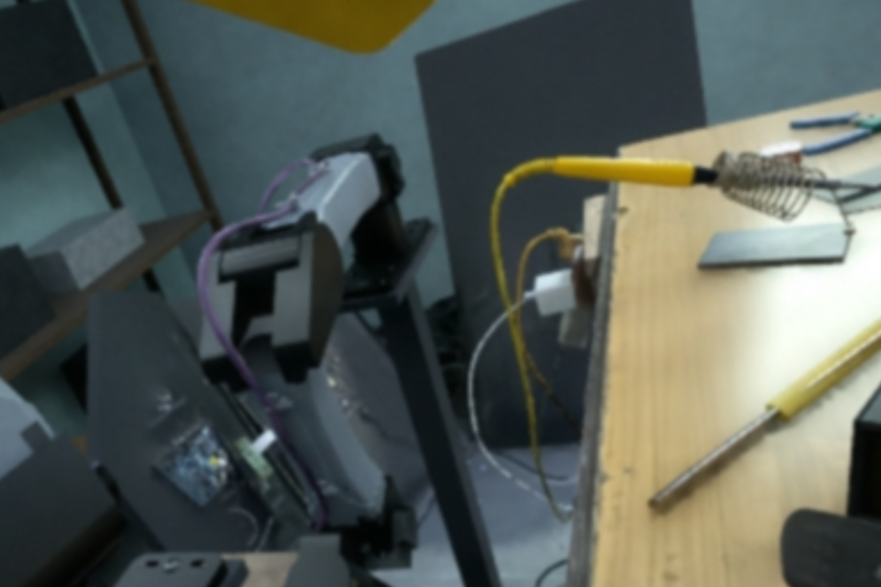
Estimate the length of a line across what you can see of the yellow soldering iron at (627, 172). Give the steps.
True size: about 12.8 cm
Opposite edges: (557, 172), (719, 172)
Size in the image = 719 - 557 = 162 px
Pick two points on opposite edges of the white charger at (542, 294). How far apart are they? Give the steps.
True size: about 6.4 cm
Opposite edges: (524, 298), (570, 289)
Size in the image = sqrt((570 - 524)^2 + (298 - 289)^2) = 47 px
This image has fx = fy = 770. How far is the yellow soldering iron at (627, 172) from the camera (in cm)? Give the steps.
Depth = focal length * true size / size in the image = 770 * 12.8 / 162 = 60.8 cm
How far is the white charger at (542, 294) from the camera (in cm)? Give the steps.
Depth = focal length * true size / size in the image = 770 * 6.4 / 47 = 104.9 cm
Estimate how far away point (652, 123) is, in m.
1.66
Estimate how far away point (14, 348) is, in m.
1.84
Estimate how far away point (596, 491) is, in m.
0.47
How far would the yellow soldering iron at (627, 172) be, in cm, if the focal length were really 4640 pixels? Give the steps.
Depth = focal length * true size / size in the image = 4640 * 12.8 / 162 = 366.6 cm
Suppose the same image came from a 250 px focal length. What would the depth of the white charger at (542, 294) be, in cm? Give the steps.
Depth = focal length * true size / size in the image = 250 * 6.4 / 47 = 34.0 cm
